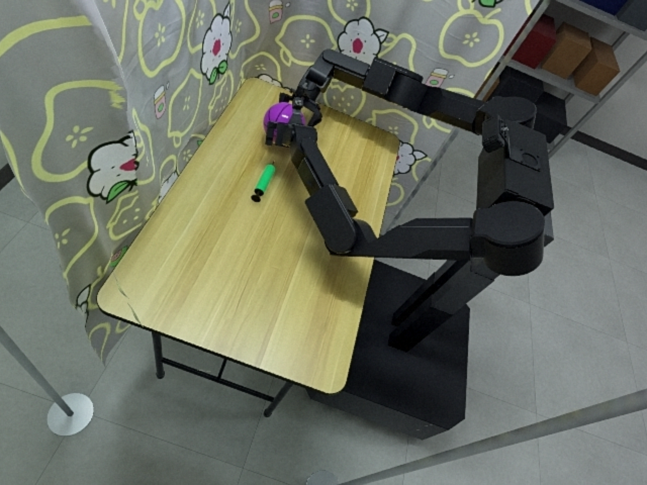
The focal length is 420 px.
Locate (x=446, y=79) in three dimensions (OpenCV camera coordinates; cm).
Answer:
(40.8, -54.2, 140.2)

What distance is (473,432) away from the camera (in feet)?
5.924

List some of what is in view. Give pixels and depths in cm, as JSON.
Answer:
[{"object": "green hand pump", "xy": [263, 184], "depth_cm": 123.0}]

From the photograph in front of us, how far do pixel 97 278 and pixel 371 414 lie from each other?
1116mm

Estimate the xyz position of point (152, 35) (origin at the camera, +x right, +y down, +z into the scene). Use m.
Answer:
(-0.355, -0.428, 0.868)

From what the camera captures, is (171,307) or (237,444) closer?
(171,307)

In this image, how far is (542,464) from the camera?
181.4 cm

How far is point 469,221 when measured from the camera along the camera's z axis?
0.889 meters

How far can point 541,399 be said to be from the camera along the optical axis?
1.991 m

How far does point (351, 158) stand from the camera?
1446mm

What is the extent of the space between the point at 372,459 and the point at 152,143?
1.381 metres

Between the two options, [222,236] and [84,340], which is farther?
[84,340]

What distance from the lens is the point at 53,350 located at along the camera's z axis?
1.530 m

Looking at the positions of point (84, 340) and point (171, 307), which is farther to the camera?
point (84, 340)

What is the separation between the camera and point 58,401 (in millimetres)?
1264

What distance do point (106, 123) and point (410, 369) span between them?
52.42 inches

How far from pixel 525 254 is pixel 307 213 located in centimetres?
62.5

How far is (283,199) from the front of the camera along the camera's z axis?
1.259 meters
